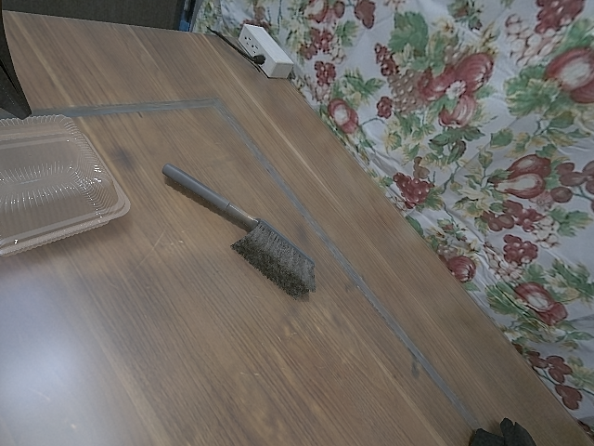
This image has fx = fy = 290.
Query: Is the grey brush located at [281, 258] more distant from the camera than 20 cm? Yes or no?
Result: yes
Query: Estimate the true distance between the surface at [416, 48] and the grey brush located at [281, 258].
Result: approx. 51 cm
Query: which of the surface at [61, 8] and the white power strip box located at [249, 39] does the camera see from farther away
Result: the surface at [61, 8]
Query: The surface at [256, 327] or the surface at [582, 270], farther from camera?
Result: the surface at [582, 270]
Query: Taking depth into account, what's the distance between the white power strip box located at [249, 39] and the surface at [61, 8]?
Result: approx. 143 cm
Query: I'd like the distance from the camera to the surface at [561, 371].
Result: approx. 63 cm
